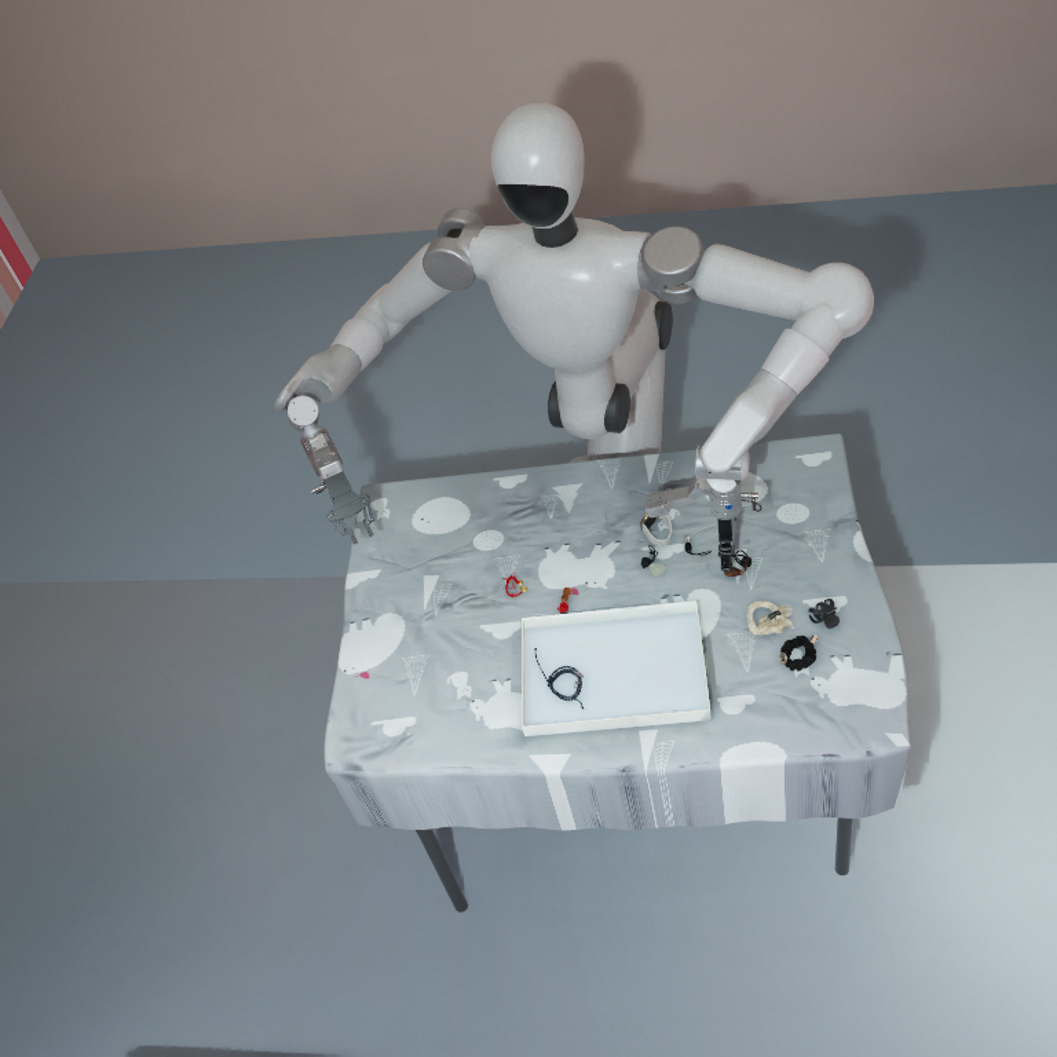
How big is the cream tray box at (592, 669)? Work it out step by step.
Real size ≈ 33.8 cm
Opposite edges: (521, 676), (704, 660)
Apparent size = √((704 - 521)² + (676 - 660)²) = 184 px
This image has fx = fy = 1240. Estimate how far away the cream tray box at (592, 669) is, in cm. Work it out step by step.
Distance from the camera = focal length · real size / apparent size = 1240 · 33.8 / 184 = 227.8 cm
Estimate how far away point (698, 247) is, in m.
2.19
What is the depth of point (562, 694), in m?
2.27
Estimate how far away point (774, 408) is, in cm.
209.7
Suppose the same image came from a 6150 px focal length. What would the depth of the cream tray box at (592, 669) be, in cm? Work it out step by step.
Distance from the camera = focal length · real size / apparent size = 6150 · 33.8 / 184 = 1129.7 cm
